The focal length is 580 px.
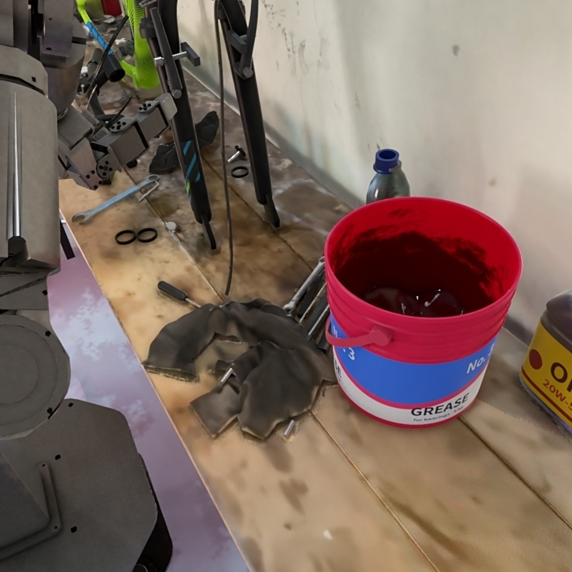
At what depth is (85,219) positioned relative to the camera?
39.66 inches

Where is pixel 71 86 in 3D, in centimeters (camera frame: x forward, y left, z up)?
(48.1, 17.8, 16.6)

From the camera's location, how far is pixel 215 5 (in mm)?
687

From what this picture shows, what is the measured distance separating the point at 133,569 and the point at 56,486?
25.0 cm

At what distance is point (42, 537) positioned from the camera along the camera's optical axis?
45.85 inches

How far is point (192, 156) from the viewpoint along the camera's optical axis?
873 millimetres

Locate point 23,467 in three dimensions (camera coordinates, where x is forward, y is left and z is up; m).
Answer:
(1.141, 0.517, -0.357)

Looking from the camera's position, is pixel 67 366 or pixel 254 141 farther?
pixel 254 141

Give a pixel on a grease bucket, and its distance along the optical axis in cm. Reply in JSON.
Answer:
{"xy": [402, 311], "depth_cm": 74.9}

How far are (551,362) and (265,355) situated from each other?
334 millimetres

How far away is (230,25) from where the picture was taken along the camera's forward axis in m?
0.81

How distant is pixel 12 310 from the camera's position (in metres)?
0.35

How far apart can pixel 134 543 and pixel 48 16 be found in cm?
105.1

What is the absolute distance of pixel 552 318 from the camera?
61.4cm

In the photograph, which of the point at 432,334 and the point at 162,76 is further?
the point at 162,76

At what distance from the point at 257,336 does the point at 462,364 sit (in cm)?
28.6

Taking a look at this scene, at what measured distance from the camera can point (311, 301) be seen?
818 millimetres

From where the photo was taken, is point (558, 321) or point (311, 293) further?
point (311, 293)
